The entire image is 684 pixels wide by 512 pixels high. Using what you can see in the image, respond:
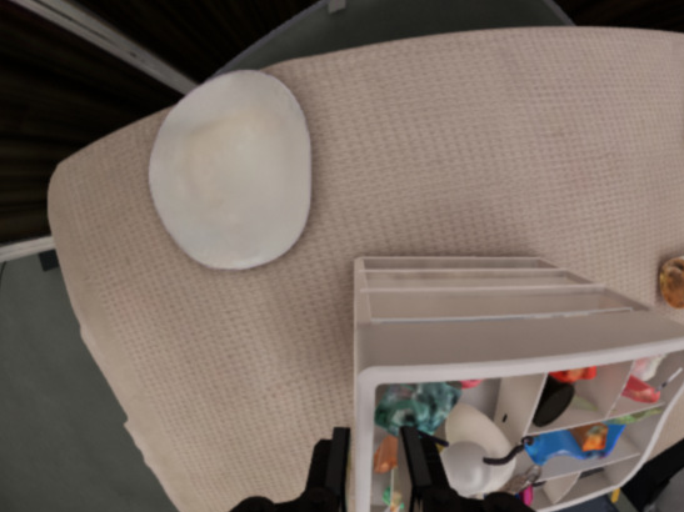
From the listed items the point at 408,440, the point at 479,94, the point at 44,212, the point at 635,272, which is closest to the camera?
the point at 408,440

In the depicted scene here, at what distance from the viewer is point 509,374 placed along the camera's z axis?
144mm

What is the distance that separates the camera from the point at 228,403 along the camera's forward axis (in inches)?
16.64

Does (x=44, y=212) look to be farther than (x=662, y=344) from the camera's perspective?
Yes

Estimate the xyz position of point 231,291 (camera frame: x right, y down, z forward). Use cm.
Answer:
(-12.1, 3.9, 39.5)

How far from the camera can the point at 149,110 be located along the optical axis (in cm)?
80.1

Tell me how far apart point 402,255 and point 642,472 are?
2.427 ft

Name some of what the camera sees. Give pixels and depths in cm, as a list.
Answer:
- white round plate [241, 216]: 37.5 cm

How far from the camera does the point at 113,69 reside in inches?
22.88

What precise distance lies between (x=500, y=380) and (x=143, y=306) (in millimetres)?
394

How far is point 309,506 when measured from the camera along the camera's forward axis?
93mm

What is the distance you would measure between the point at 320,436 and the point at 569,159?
0.445 meters

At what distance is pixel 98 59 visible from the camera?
1.714ft

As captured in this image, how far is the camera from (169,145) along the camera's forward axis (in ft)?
1.174

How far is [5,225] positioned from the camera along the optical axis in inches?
19.12

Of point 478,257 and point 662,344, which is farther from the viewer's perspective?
point 478,257

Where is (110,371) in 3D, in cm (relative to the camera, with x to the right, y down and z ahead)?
(-31.7, 15.5, 42.3)

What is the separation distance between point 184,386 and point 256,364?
0.109m
